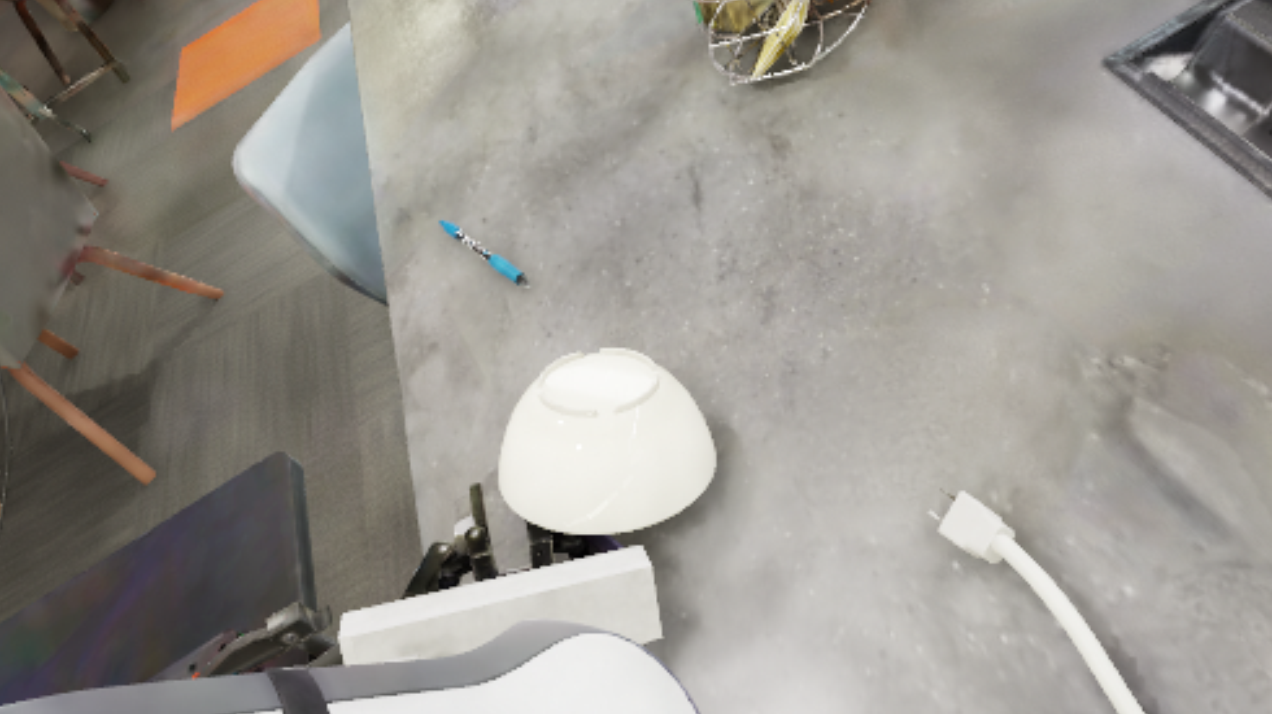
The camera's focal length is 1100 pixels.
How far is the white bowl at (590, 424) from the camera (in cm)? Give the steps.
Physical size ~ 12.2 cm
Opposite edges: (504, 441), (713, 441)
Apparent size = 713 - 504 = 209 px
Depth = focal length * physical size / apparent size = 1100 * 12.2 / 209 = 64.2 cm
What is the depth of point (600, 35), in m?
1.05
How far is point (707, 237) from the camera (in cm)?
80.7
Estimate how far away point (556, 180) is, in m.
0.94
